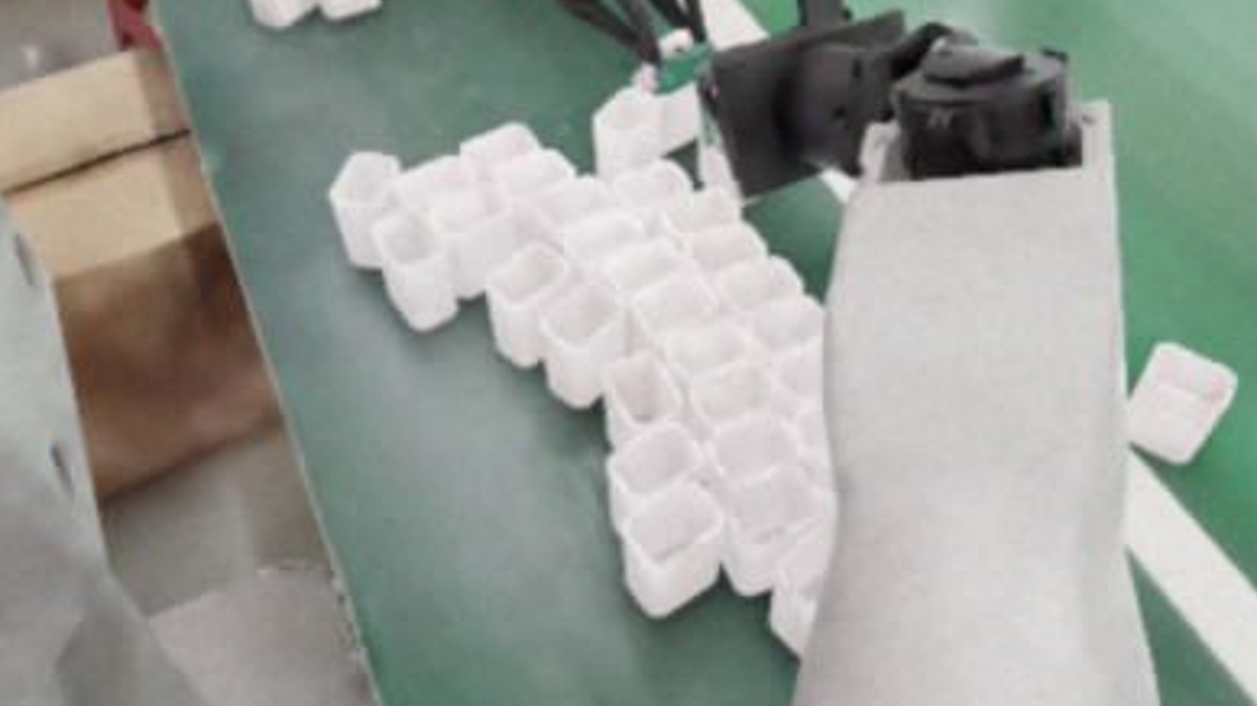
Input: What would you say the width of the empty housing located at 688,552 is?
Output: 56 mm.
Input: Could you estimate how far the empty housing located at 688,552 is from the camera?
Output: 502 mm.
